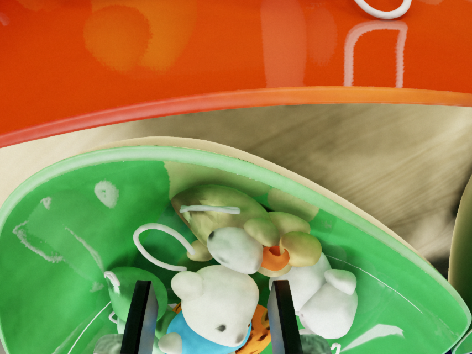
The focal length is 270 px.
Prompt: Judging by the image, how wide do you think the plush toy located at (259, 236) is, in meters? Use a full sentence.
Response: From the image, the width of the plush toy located at (259, 236) is estimated at 0.033 m.

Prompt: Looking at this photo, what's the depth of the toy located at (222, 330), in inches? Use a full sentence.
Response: The camera sees the toy located at (222, 330) at a depth of 4.5 in.

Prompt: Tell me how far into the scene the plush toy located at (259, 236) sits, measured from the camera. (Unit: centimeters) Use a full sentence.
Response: From the lens, the plush toy located at (259, 236) is about 10.6 cm away.

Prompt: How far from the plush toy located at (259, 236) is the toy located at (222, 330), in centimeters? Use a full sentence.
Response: The distance of the toy located at (222, 330) from the plush toy located at (259, 236) is about 4.6 cm.

